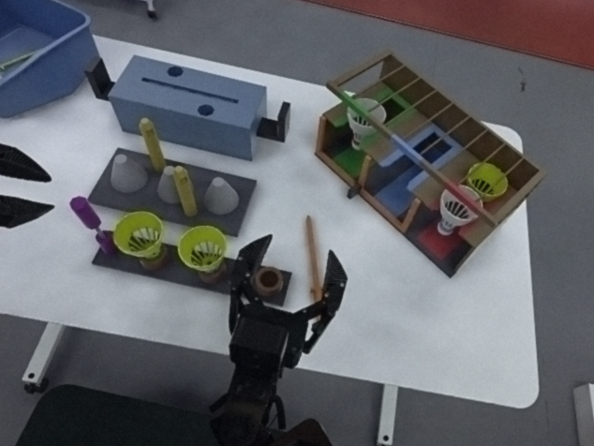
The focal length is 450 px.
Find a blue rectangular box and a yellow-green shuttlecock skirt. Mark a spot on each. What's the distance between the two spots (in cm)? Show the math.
Blue rectangular box: at (224, 107), depth ≈ 78.3 cm
Yellow-green shuttlecock skirt: at (186, 249), depth ≈ 65.3 cm
Gap across the image ≈ 24.4 cm
Depth gap = 78.3 − 65.3 = 13.0 cm
Distance = √(gap across the image² + depth gap²) = √(24.4² + 13.0²) = 27.6 cm
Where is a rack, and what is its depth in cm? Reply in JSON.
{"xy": [406, 174], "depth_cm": 87.8}
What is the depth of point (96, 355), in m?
1.370
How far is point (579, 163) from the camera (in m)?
2.106
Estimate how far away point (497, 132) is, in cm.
98.6
